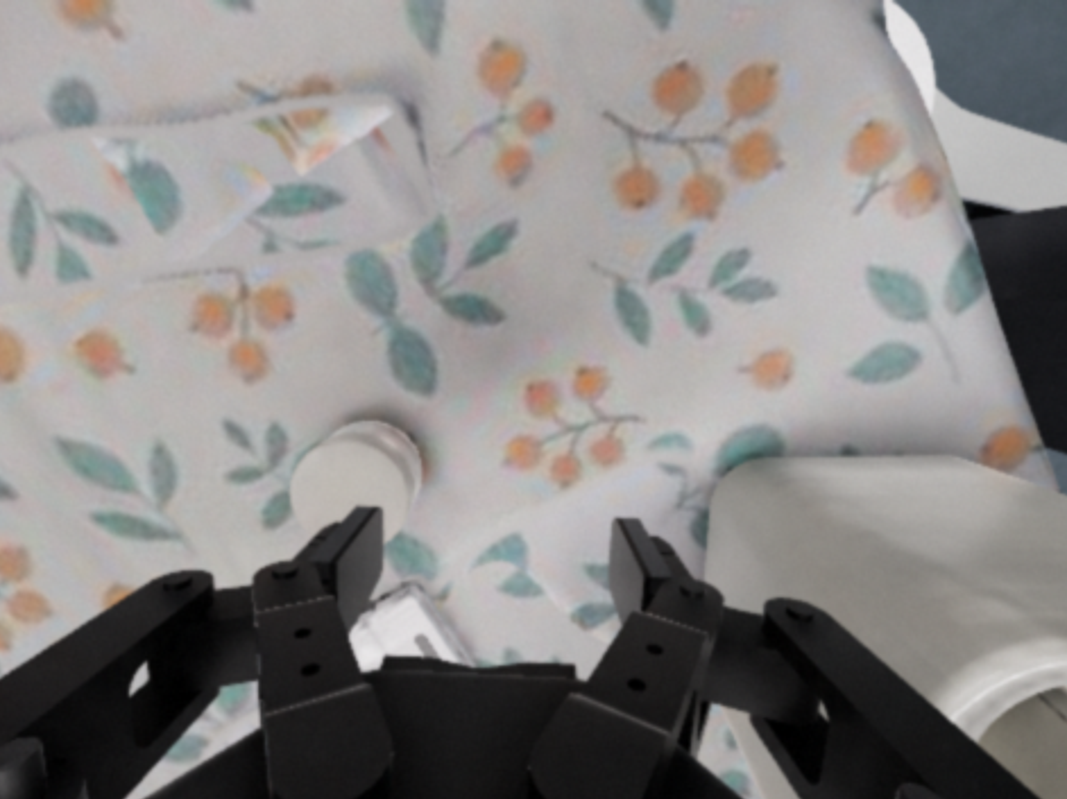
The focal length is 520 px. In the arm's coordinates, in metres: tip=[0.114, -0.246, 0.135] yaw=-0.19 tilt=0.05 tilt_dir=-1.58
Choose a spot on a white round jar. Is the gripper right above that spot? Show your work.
White round jar: pixel (368, 428)
Going straight down, the gripper lands at: (505, 436)
Error right in the picture ≈ -0.064 m
Error up in the picture ≈ 0.006 m
Picture right, in the arm's axes = (cos(yaw), sin(yaw)) = (cos(-0.19), sin(-0.19)) = (0.982, -0.189)
Picture up, in the arm's axes = (-sin(yaw), cos(yaw)) = (0.189, 0.982)
Move = error right × picture right + error up × picture up = -0.064 × (0.982, -0.189) + 0.006 × (0.189, 0.982) = (-0.062, 0.018) m
New position = tip + move = (0.114, -0.246) + (-0.062, 0.018) = (0.052, -0.228) m
Distance to move = √((-0.062)² + 0.018²) = 0.065 m
Lined up (within 0.02 m)? 0.065 ≥ 0.02, so no
